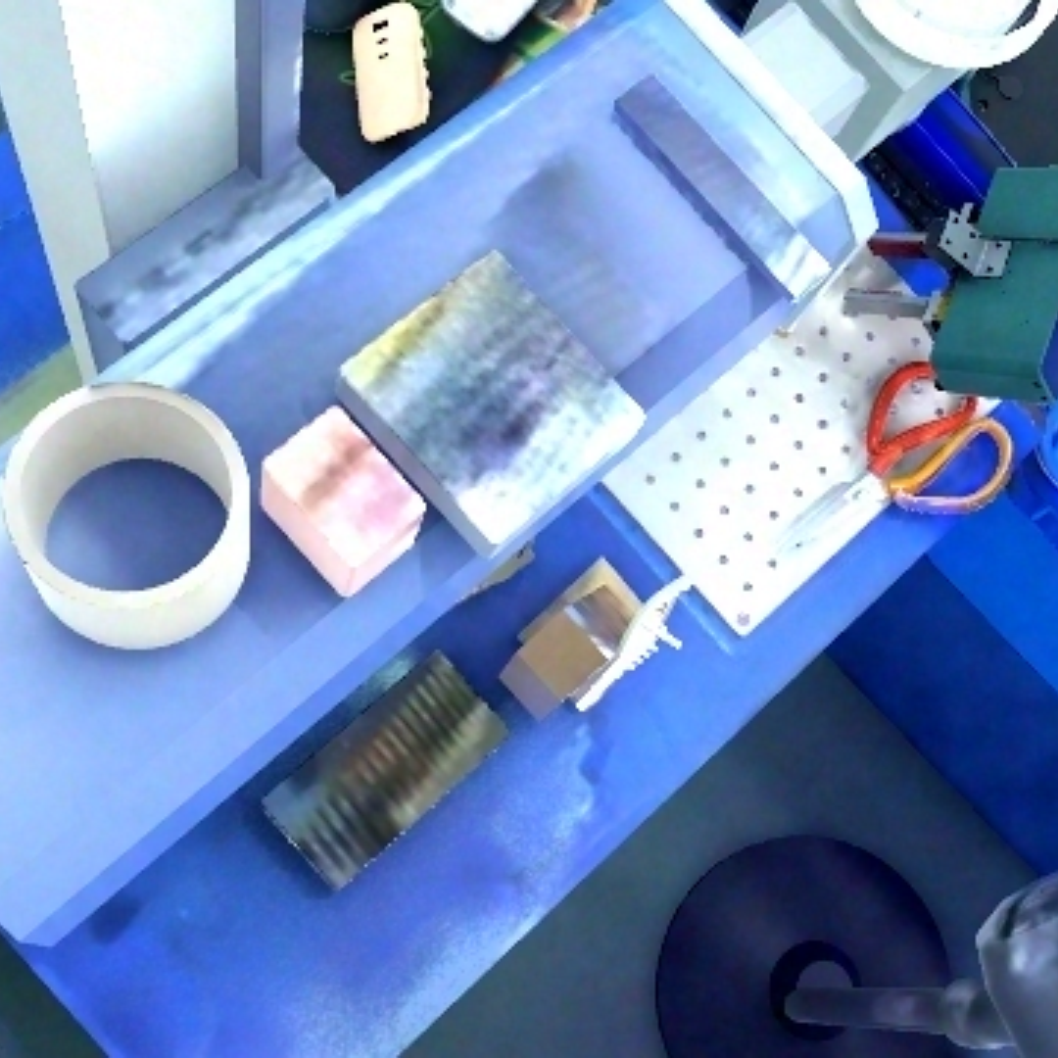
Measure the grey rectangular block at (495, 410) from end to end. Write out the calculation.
Actual size ~ 9.8 cm
Edge pixels: (408, 313), (569, 493)
Size in pixels = sqrt((569 - 408)**2 + (493 - 313)**2) = 241 px
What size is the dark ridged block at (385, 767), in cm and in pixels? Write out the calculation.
Actual size ~ 13.9 cm
Edge pixels: (297, 847), (472, 690)
Size in pixels = sqrt((472 - 297)**2 + (847 - 690)**2) = 235 px
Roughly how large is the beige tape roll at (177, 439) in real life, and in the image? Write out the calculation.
Actual size ~ 8.3 cm
Edge pixels: (3, 515), (249, 515)
Size in pixels = 249 - 3 = 246 px
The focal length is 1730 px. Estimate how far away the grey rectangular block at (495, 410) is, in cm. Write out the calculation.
Depth = focal length * actual size / size in pixels = 1730 * 9.8 / 241 = 70.3 cm
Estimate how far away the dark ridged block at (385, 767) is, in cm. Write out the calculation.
Depth = focal length * actual size / size in pixels = 1730 * 13.9 / 235 = 102.3 cm
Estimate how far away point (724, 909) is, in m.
1.790
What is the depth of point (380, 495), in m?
0.656
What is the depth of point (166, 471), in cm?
69.8
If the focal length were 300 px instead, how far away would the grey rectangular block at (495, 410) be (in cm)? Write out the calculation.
Depth = focal length * actual size / size in pixels = 300 * 9.8 / 241 = 12.2 cm
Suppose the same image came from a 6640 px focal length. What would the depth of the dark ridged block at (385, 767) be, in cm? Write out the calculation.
Depth = focal length * actual size / size in pixels = 6640 * 13.9 / 235 = 392.7 cm
